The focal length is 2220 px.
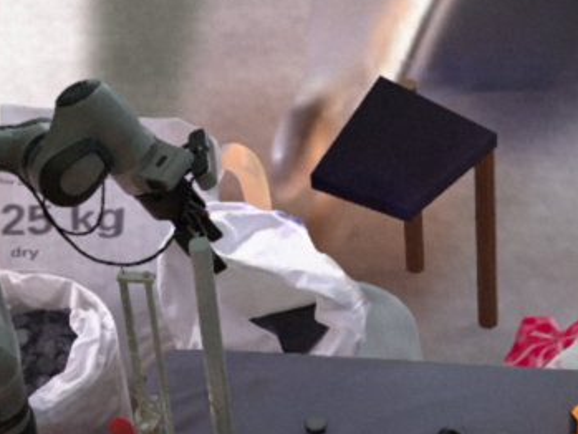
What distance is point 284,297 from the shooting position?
152.90 inches

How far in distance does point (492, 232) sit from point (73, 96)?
1.31 meters

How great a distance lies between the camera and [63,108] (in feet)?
10.22

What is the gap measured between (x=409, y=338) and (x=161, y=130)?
607mm

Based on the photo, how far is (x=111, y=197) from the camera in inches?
160.68

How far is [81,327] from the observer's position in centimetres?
374.6

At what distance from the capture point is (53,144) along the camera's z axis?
3.12 meters

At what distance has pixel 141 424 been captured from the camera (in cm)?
308.9

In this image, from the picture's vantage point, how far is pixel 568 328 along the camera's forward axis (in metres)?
4.00

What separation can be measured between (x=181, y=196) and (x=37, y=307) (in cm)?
78.6

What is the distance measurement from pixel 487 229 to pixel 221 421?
4.100 ft

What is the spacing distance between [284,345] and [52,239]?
540 millimetres

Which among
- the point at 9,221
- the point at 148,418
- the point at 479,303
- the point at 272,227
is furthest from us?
the point at 479,303

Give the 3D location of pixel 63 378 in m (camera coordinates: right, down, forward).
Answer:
(-0.372, 0.267, 3.660)

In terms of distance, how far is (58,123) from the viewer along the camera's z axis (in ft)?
10.24

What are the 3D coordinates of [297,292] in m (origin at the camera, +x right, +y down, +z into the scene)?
(0.014, 0.132, 3.883)

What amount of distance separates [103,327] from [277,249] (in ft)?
1.11

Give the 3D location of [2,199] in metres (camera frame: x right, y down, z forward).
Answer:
(-0.521, -0.032, 4.028)

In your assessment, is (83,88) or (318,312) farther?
(318,312)

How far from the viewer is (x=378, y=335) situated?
3.89 metres

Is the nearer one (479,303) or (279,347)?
(279,347)

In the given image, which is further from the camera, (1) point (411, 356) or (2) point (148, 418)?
(1) point (411, 356)

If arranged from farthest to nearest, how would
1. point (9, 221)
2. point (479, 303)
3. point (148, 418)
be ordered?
point (479, 303), point (9, 221), point (148, 418)
